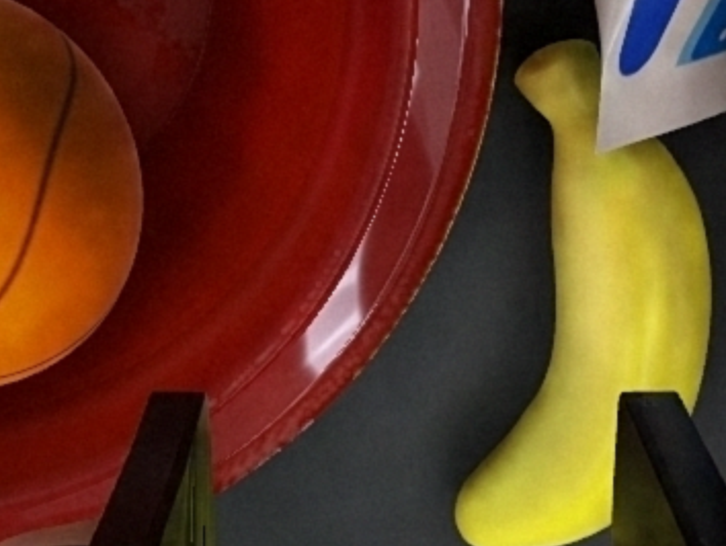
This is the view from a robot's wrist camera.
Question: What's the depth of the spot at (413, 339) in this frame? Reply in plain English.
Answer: 242 mm from the camera.

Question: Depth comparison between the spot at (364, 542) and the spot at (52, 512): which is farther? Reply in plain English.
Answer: It would be the spot at (364, 542).

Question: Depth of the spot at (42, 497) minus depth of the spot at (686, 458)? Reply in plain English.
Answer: It's 58 mm deeper.

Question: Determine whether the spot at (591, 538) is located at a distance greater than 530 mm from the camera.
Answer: Nope.

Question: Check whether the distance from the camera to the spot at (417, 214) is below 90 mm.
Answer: Nope.

